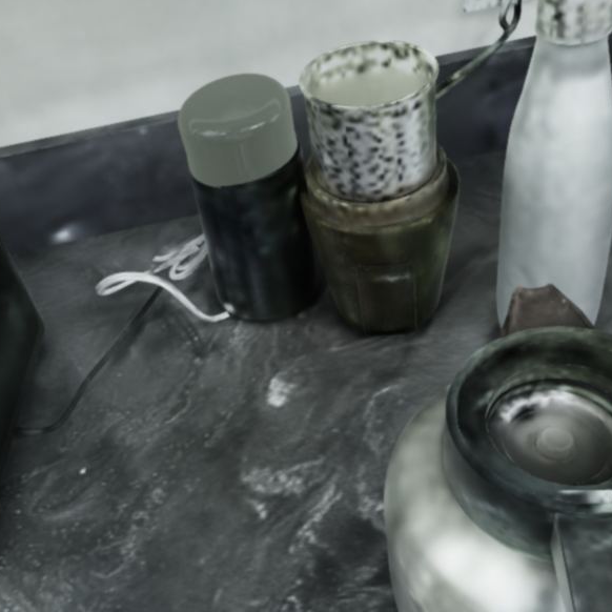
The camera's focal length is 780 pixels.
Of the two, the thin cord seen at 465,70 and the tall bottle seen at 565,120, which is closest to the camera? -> tall bottle
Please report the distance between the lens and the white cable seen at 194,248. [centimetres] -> 67.8
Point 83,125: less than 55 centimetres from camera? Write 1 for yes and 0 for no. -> 0
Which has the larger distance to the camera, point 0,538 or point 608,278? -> point 608,278
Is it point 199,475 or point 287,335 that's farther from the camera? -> point 287,335
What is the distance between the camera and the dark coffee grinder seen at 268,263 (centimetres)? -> 59.1
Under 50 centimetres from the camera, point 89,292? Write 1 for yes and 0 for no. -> 0
